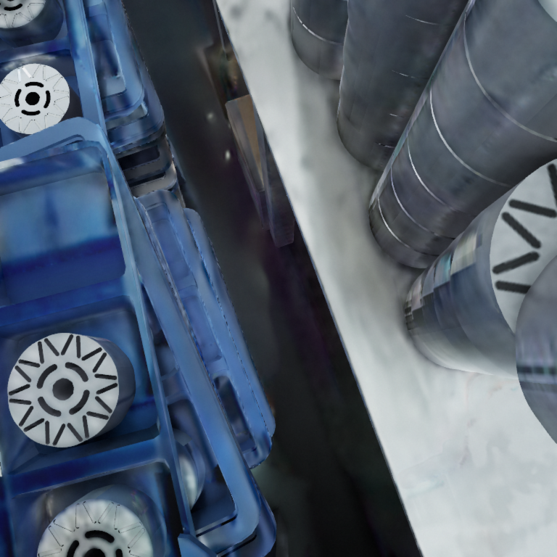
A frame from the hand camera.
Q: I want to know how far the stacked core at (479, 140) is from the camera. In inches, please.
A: 7.6 inches
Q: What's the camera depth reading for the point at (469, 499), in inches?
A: 13.9 inches
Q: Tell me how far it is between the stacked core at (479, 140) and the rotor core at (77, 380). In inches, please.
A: 11.4 inches
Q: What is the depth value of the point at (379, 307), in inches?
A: 14.5 inches
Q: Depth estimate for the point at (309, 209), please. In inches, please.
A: 14.8 inches
